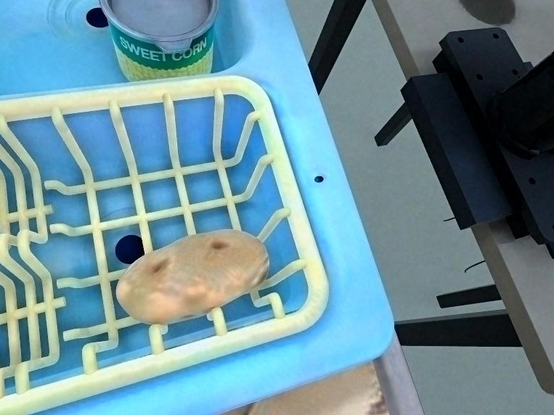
[INFO] distance the brown potato near x=227, y=275 to the surface at x=500, y=242: 27.3 cm.
[INFO] the surface at x=500, y=242 farther than the brown potato near x=227, y=275 by: 16.8 cm.
[INFO] the yellow dish rack near x=129, y=97 z-depth: 18.1 cm.
[INFO] measured depth of the surface at x=469, y=303: 97.3 cm.
[INFO] farther of the surface at x=289, y=35 and the surface at x=288, y=322: The surface at x=289, y=35.
[INFO] measured depth of the surface at x=470, y=315: 49.4 cm.
[INFO] the surface at x=200, y=251 observed depth: 17.2 cm.
